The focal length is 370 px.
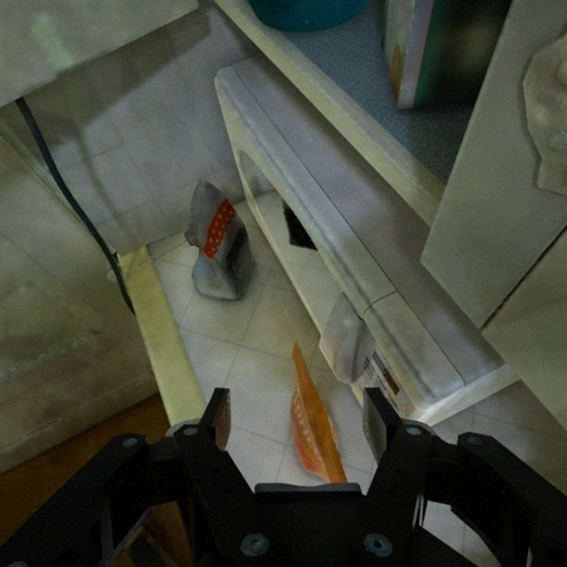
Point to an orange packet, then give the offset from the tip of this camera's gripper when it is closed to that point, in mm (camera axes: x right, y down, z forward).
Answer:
[308,444], offset (20, 115, 217)

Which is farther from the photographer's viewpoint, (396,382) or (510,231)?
(396,382)

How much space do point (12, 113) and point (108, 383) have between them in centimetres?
103.0

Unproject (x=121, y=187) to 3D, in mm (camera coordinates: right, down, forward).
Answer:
(-245, -146, 563)

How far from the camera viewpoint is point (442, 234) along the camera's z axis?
173 mm

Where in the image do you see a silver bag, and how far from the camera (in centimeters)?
(207, 210), 48.6 centimeters

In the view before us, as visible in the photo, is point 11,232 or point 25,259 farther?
point 25,259

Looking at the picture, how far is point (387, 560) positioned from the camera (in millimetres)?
74

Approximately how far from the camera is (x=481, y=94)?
12.0cm

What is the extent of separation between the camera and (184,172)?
59.4cm

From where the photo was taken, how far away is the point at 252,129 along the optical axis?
1.329 ft

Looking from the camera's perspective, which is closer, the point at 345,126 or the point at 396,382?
the point at 345,126

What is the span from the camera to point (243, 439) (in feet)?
1.596

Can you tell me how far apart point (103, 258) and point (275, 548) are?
0.676m

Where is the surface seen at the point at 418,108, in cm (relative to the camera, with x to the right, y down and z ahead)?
(8.7, -11.2, 23.8)

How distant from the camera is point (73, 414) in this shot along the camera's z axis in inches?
51.21

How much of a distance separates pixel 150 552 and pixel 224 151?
3.753ft

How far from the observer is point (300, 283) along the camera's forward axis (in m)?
0.511

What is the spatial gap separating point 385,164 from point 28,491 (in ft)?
5.549
